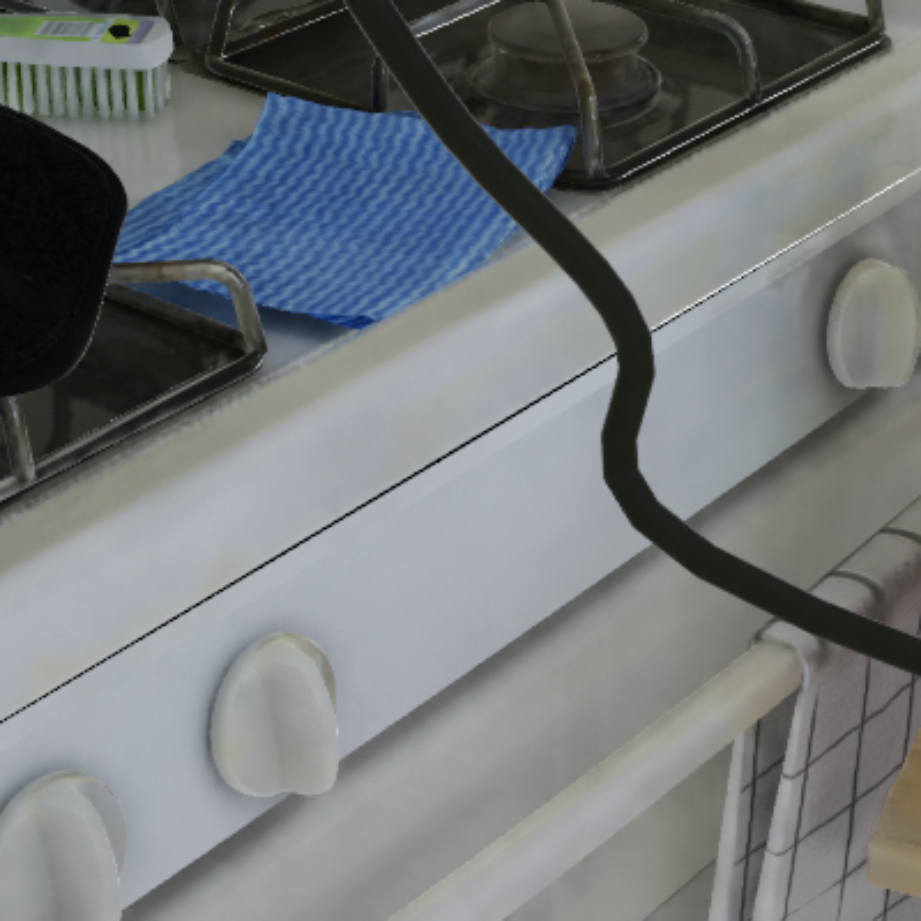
Prompt: Would a 1 inch slot accommodate the stove knob at (x=284, y=731) widthwise? Reply YES or NO.
Response: NO

Prompt: How much distance separates the camera from the burner grate at (x=42, y=466)?
Response: 31.3 inches

Prompt: Estimate how far from the lens the stove knob at (x=284, y=731) is.
Response: 31.3 inches

